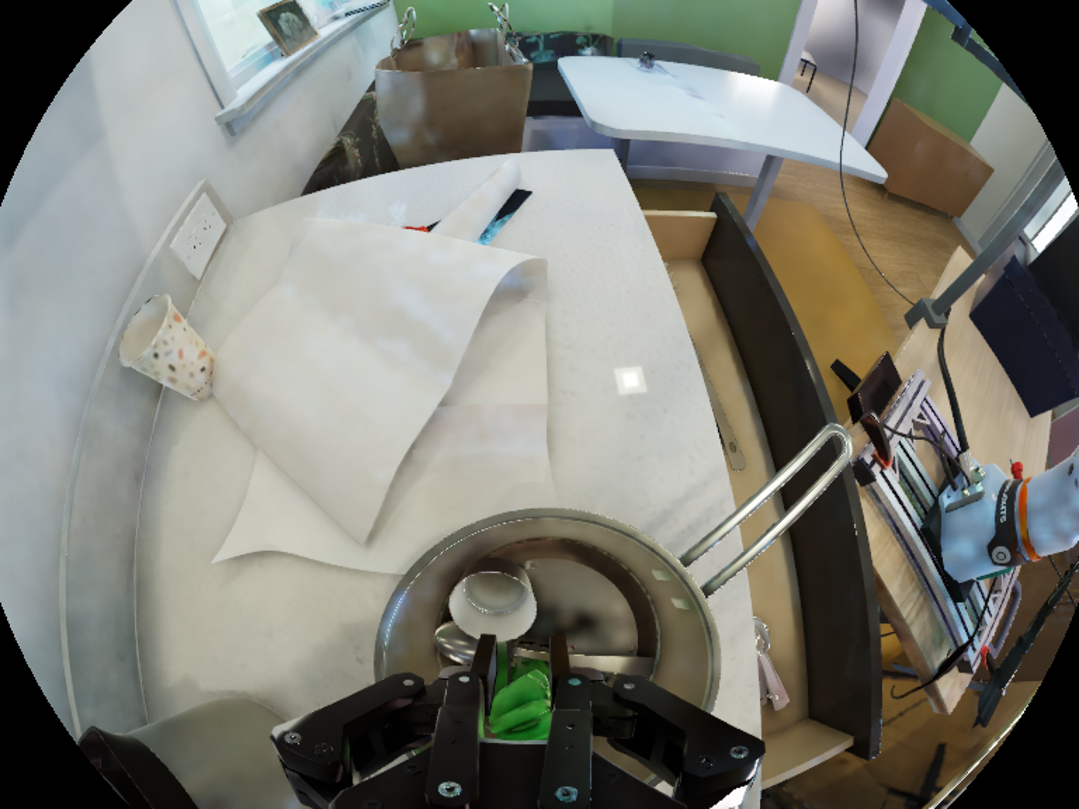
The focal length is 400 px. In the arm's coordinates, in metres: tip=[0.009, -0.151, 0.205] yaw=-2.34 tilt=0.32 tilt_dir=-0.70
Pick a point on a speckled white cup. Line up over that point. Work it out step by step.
Speckled white cup: pixel (167, 346)
Where the gripper would land: (533, 623)
Offset right in the picture ≈ -0.355 m
Offset up in the picture ≈ 0.198 m
Picture right, in the arm's axes = (cos(yaw), sin(yaw)) = (cos(-2.34), sin(-2.34)) = (-0.696, -0.718)
Picture up, in the arm's axes = (-sin(yaw), cos(yaw)) = (0.718, -0.696)
Move = offset right × picture right + offset up × picture up = -0.355 × (-0.696, -0.718) + 0.198 × (0.718, -0.696) = (0.389, 0.117) m
New position = tip + move = (0.009, -0.151) + (0.389, 0.117) = (0.398, -0.034) m
Distance to move = √(0.389² + 0.117²) = 0.406 m
Lined up already (within 0.02 m)? 0.406 ≥ 0.02, so no
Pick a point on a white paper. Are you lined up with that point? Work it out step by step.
White paper: pixel (468, 224)
Where the gripper would land: (533, 623)
Offset right in the picture ≈ -0.072 m
Offset up in the picture ≈ 0.377 m
Picture right, in the arm's axes = (cos(yaw), sin(yaw)) = (cos(-2.34), sin(-2.34)) = (-0.696, -0.718)
Picture up, in the arm's axes = (-sin(yaw), cos(yaw)) = (0.718, -0.696)
Move = offset right × picture right + offset up × picture up = -0.072 × (-0.696, -0.718) + 0.377 × (0.718, -0.696) = (0.321, -0.211) m
New position = tip + move = (0.009, -0.151) + (0.321, -0.211) = (0.330, -0.362) m
Distance to move = √(0.321² + (-0.211)²) = 0.384 m
Lined up (within 0.02 m)? 0.384 ≥ 0.02, so no
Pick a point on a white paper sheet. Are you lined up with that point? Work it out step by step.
White paper sheet: pixel (416, 413)
Where the gripper would land: (533, 623)
Offset right in the picture ≈ -0.082 m
Offset up in the picture ≈ 0.145 m
Picture right, in the arm's axes = (cos(yaw), sin(yaw)) = (cos(-2.34), sin(-2.34)) = (-0.696, -0.718)
Picture up, in the arm's axes = (-sin(yaw), cos(yaw)) = (0.718, -0.696)
Move = offset right × picture right + offset up × picture up = -0.082 × (-0.696, -0.718) + 0.145 × (0.718, -0.696) = (0.161, -0.042) m
New position = tip + move = (0.009, -0.151) + (0.161, -0.042) = (0.170, -0.193) m
Distance to move = √(0.161² + (-0.042)²) = 0.166 m
Lined up (within 0.02 m)? 0.166 ≥ 0.02, so no
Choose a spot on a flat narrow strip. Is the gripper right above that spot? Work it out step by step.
Flat narrow strip: pixel (510, 205)
Where the gripper would land: (533, 623)
Offset right in the picture ≈ -0.030 m
Offset up in the picture ≈ 0.433 m
Picture right, in the arm's axes = (cos(yaw), sin(yaw)) = (cos(-2.34), sin(-2.34)) = (-0.696, -0.718)
Picture up, in the arm's axes = (-sin(yaw), cos(yaw)) = (0.718, -0.696)
Move = offset right × picture right + offset up × picture up = -0.030 × (-0.696, -0.718) + 0.433 × (0.718, -0.696) = (0.332, -0.280) m
New position = tip + move = (0.009, -0.151) + (0.332, -0.280) = (0.341, -0.431) m
Distance to move = √(0.332² + (-0.280)²) = 0.434 m
Lined up (within 0.02 m)? 0.434 ≥ 0.02, so no
